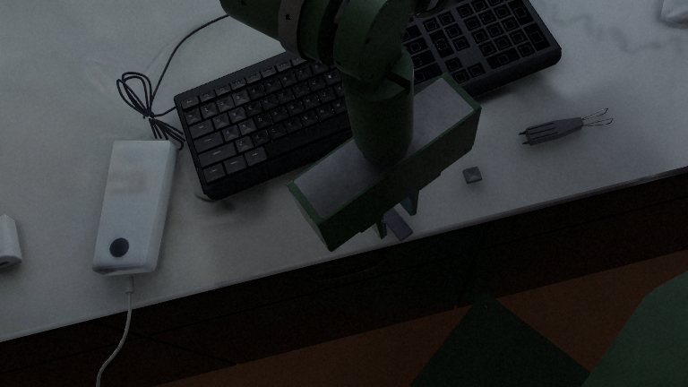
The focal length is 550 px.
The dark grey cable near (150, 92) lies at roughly 632 mm from the camera.
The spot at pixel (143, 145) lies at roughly 621 mm from the camera.
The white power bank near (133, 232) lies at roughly 582 mm from the camera.
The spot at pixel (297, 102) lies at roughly 623 mm from the camera.
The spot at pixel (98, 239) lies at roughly 584 mm from the camera.
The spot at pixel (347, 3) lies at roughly 275 mm from the camera.
